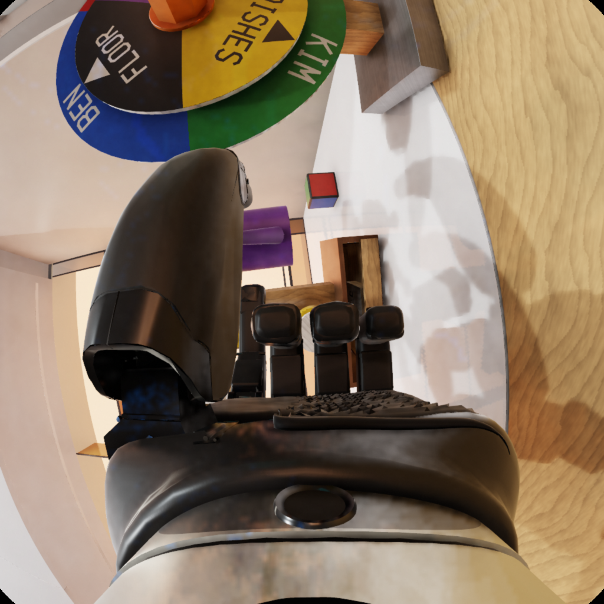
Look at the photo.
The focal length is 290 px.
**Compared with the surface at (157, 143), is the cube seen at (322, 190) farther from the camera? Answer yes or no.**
Yes

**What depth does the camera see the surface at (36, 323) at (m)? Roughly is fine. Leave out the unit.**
0.56

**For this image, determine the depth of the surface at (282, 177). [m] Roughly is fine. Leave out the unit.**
0.50

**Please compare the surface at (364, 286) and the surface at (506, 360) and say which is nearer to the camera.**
surface at (506, 360)

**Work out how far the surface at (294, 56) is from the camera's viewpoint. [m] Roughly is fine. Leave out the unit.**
0.10

